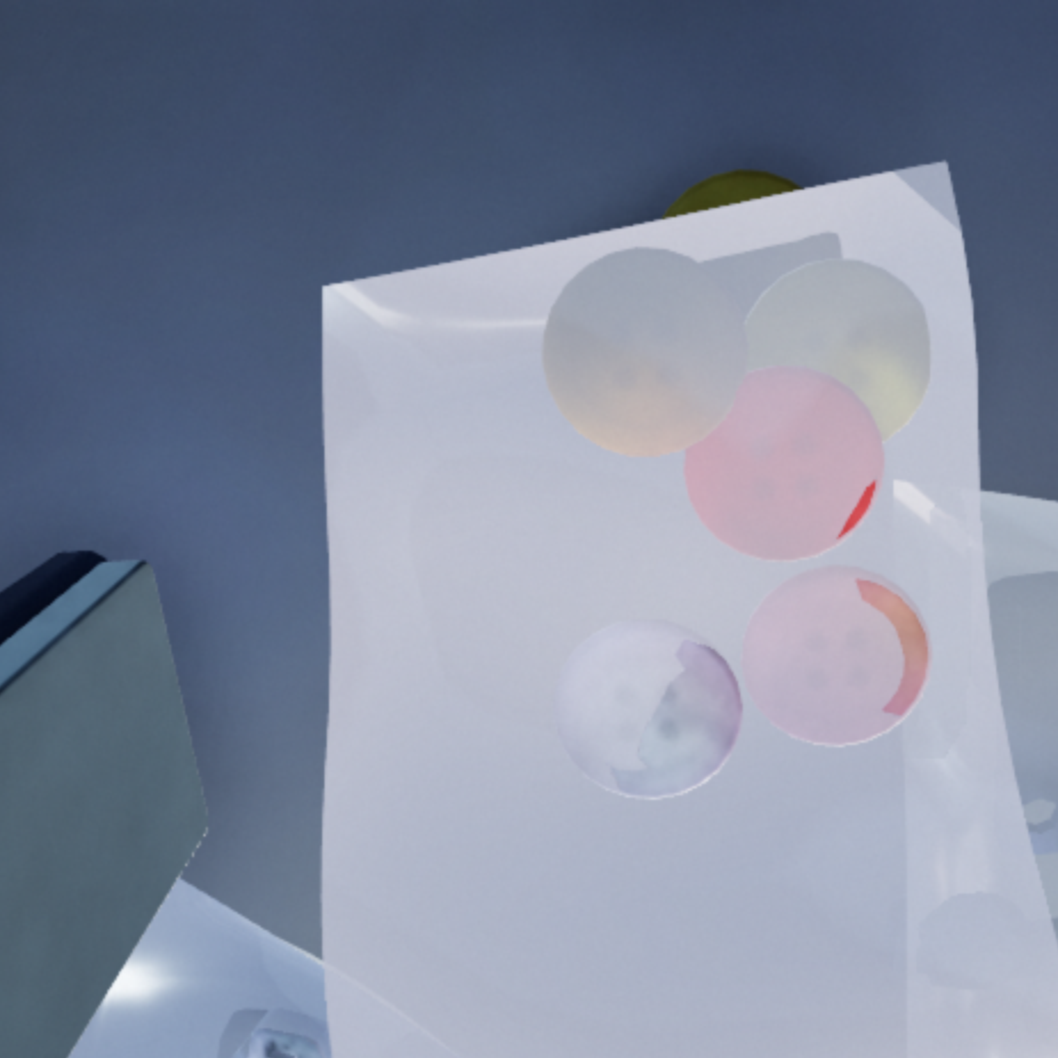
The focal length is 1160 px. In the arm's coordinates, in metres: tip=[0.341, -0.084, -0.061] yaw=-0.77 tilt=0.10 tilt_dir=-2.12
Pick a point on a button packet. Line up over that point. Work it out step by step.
Button packet: pixel (604, 723)
Where the gripper would land: (634, 617)
Gap right in the picture ≈ -0.002 m
Gap up in the picture ≈ -0.009 m
Picture right, in the arm's axes = (cos(yaw), sin(yaw)) = (cos(-0.77), sin(-0.77)) = (0.718, -0.696)
Picture up, in the arm's axes = (-sin(yaw), cos(yaw)) = (0.696, 0.718)
Move = gap right * picture right + gap up * picture up = -0.002 * (0.718, -0.696) + (-0.009) * (0.696, 0.718) = (-0.008, -0.005) m
Goal = tip + move = (0.341, -0.084) + (-0.008, -0.005) = (0.333, -0.089) m
Length of the move = sqrt((-0.008)^2 + (-0.005)^2) = 0.009 m
Lined up before the move (within 0.02 m)? 0.009 < 0.02, so yes
